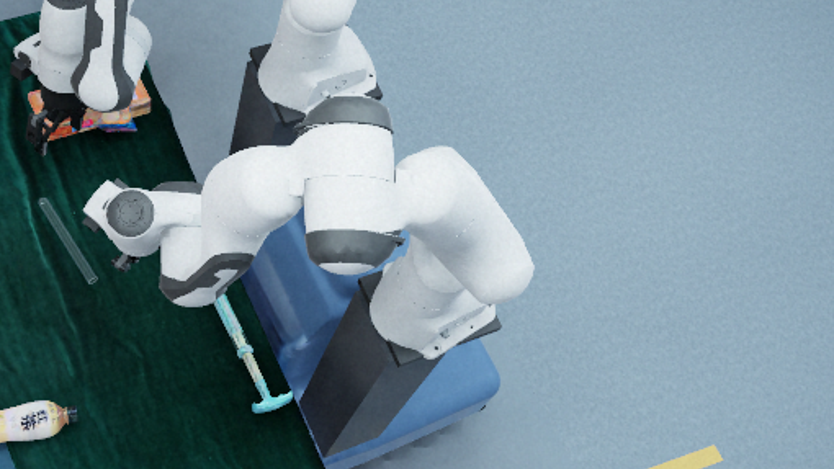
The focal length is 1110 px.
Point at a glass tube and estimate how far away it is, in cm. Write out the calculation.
Position in the image: (53, 213)
Edges: (40, 197), (94, 282)
Apparent size = sqrt((94 - 40)**2 + (282 - 197)**2) = 101 px
Actual size ~ 19.4 cm
Depth = focal length * actual size / apparent size = 1110 * 19.4 / 101 = 213.2 cm
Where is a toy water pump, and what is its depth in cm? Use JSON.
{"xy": [237, 340], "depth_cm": 204.3}
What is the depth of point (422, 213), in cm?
134.6
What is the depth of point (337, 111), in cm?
131.6
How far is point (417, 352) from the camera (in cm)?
189.3
